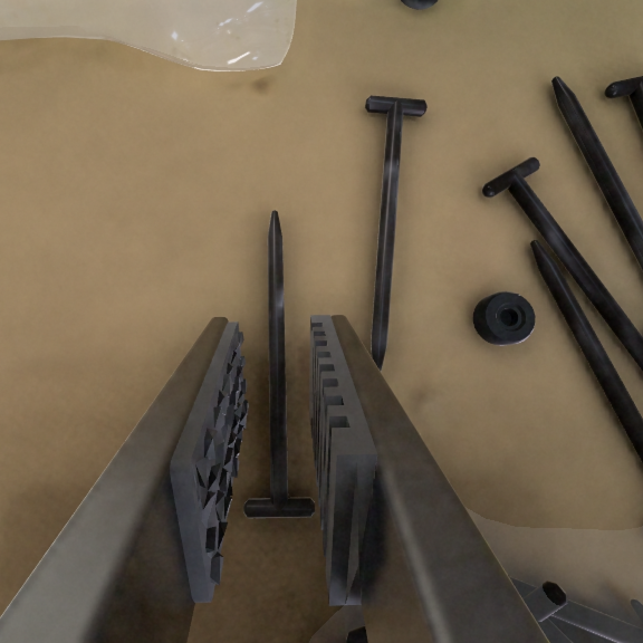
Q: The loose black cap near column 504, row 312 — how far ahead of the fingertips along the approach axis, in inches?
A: About 1.1 inches
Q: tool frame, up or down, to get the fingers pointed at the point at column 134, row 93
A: Up
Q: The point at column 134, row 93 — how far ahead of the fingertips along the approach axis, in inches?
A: About 2.9 inches
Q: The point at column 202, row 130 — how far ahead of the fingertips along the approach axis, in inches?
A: About 2.6 inches
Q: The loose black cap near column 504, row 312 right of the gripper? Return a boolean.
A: True
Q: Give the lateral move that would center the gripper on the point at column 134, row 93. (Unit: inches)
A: Left: 1.9 inches
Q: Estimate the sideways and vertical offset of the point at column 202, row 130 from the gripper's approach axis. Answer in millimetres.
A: Left: 26 millimetres, up: 53 millimetres
